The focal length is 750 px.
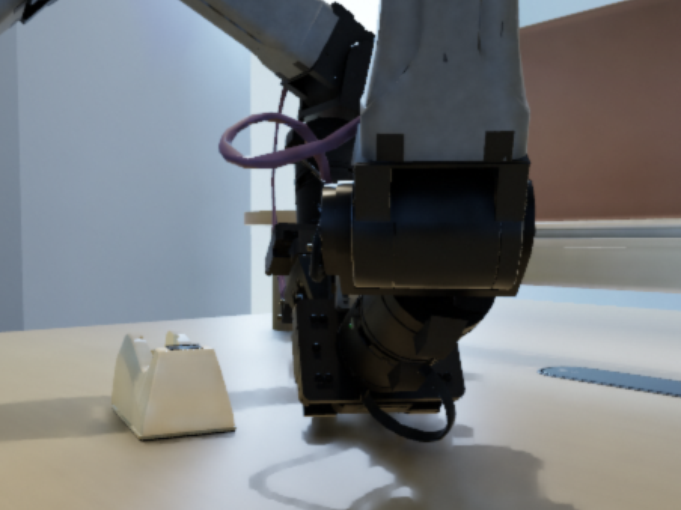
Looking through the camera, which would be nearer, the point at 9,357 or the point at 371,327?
the point at 371,327

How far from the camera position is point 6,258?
2.02 meters

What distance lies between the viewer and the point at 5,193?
2.02m

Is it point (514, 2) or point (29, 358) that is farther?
point (29, 358)

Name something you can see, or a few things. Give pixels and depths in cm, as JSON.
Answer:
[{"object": "white tape dispenser", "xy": [178, 388], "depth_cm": 43.8}]

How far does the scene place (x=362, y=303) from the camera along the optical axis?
1.309 ft

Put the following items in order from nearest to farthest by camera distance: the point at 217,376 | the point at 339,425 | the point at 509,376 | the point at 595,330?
the point at 217,376, the point at 339,425, the point at 509,376, the point at 595,330

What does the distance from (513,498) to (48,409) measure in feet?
1.07

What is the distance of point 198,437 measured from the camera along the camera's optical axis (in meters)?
0.44

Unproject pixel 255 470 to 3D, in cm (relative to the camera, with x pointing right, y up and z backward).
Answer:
(-4.4, -11.1, -37.9)

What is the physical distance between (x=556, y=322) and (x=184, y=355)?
2.605 ft

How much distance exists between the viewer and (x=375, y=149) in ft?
0.93

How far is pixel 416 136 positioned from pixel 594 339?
0.72 metres

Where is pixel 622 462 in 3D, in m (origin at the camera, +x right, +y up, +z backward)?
(0.152, -0.112, -0.405)

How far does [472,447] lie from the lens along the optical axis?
0.43 m

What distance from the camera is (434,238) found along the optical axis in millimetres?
295

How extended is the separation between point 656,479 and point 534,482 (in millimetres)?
63

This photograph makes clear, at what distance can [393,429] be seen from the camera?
0.43 m
